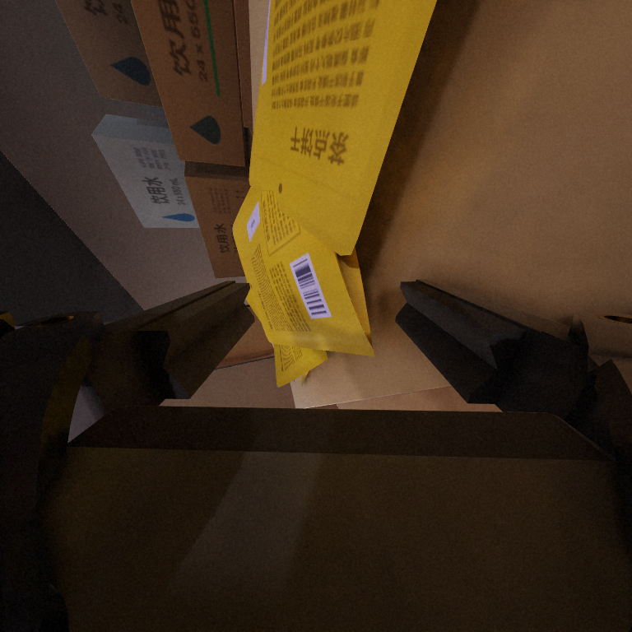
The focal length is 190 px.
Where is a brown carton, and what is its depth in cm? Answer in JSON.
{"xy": [185, 80], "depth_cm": 52.8}
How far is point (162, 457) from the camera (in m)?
0.018
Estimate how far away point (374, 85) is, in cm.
6.0
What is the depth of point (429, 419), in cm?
2.1
